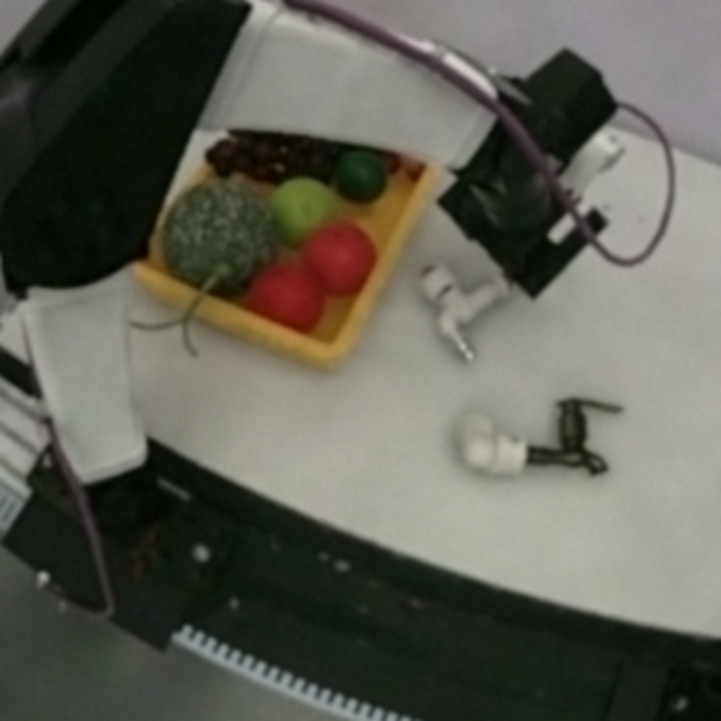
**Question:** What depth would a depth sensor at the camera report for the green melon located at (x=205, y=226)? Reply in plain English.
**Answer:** Depth: 0.514 m.

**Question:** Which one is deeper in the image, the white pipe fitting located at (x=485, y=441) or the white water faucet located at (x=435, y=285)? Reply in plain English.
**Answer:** I'd go with the white water faucet.

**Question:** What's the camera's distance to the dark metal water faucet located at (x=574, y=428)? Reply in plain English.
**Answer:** 0.532 m from the camera.

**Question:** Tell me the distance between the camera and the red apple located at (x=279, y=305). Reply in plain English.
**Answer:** It's about 0.535 m away.

